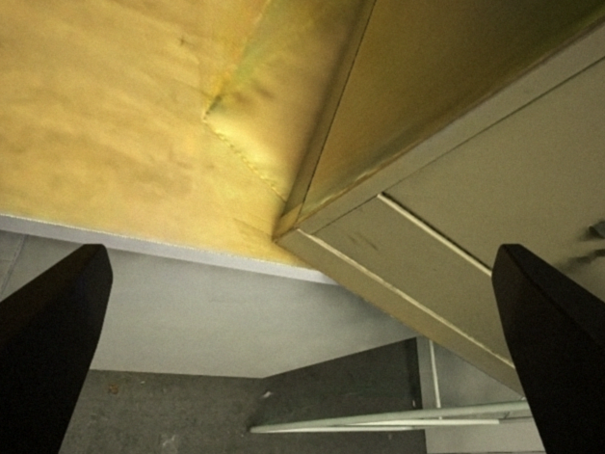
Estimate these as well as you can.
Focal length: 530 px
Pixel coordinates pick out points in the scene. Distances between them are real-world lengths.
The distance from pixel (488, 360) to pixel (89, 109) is 16.8 inches.
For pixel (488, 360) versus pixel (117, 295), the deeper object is pixel (117, 295).
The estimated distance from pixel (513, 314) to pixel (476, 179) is 9.5 inches.
